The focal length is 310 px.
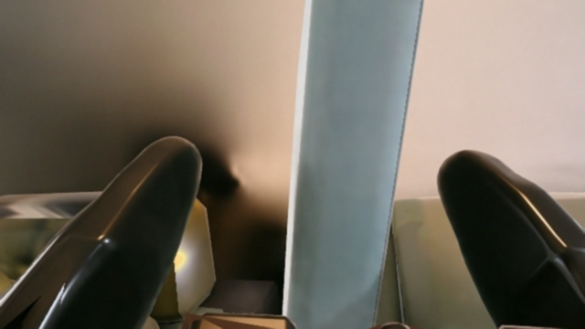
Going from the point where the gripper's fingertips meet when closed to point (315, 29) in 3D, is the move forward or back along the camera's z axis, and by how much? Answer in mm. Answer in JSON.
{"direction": "back", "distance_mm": 38}

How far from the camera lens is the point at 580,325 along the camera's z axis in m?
0.053

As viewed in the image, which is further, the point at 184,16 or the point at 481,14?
the point at 184,16

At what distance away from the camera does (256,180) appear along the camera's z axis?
3.308 feet

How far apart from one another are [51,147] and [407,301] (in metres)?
1.301

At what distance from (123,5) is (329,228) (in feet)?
3.992

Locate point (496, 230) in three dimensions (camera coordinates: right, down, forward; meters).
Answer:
(0.046, 0.015, 0.071)

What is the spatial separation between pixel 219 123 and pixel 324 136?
0.975m

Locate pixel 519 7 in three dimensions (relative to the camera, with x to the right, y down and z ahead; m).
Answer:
(0.560, -0.386, 0.775)

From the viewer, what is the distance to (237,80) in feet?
3.184

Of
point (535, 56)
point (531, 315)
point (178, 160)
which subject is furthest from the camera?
point (535, 56)

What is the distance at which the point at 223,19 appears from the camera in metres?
0.950

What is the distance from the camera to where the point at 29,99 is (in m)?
1.165

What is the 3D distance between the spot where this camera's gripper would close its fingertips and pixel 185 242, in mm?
838

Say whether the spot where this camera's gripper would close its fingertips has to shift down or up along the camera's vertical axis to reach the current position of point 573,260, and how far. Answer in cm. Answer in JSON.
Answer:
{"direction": "down", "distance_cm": 2.0}

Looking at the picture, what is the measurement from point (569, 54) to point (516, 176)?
0.970 m

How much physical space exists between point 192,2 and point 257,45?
24.7 cm

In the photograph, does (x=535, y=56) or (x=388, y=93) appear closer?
(x=388, y=93)

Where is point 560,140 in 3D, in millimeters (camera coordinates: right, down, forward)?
(682, -62, 799)

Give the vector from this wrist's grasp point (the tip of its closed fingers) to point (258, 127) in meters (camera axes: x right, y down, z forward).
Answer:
(-0.116, -0.112, 0.873)

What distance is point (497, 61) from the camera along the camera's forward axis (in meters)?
0.804

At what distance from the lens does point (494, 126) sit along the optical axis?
2.718ft

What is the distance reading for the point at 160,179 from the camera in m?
0.075

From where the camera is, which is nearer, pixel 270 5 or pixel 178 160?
pixel 178 160

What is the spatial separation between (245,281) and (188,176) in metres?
1.066

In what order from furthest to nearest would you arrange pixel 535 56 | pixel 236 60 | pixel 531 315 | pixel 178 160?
pixel 236 60 → pixel 535 56 → pixel 178 160 → pixel 531 315

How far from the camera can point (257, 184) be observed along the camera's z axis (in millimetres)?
1009
